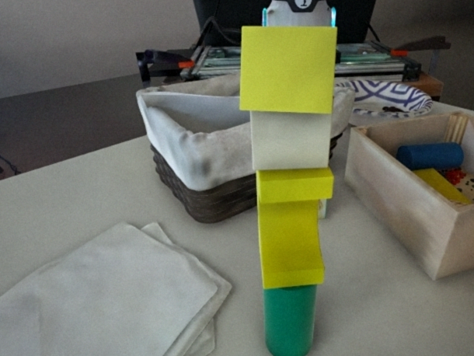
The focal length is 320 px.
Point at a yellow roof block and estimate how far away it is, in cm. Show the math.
Pixel: (280, 66)
Opposite edges: (241, 67), (334, 70)
Size in the image = sqrt((334 - 241)^2 + (70 - 67)^2) = 93 px
Actual size ≈ 2.9 cm
Depth = focal length * actual size / size in the image = 320 * 2.9 / 93 = 10.0 cm
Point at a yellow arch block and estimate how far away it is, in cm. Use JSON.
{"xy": [284, 221], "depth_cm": 15.3}
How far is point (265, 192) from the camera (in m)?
0.122
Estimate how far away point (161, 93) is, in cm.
25.0
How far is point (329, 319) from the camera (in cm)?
19.9
